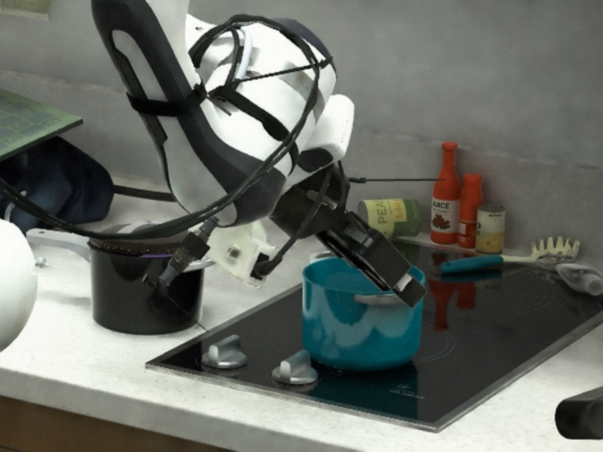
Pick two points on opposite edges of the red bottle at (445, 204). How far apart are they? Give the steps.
Real span ~ 11.1 cm
Edges: (444, 244), (449, 142)
Span in the image = sqrt((449 - 444)**2 + (244 - 142)**2) = 102 px
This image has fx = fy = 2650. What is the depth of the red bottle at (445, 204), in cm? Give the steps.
Depth = focal length * real span / span in the image = 2650 * 11.1 / 102 = 288.4 cm
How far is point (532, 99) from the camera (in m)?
2.805
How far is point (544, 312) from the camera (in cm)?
261.5
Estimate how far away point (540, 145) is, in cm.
281.3
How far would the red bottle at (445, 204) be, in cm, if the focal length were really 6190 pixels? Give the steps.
Depth = focal length * real span / span in the image = 6190 * 11.1 / 102 = 673.6 cm
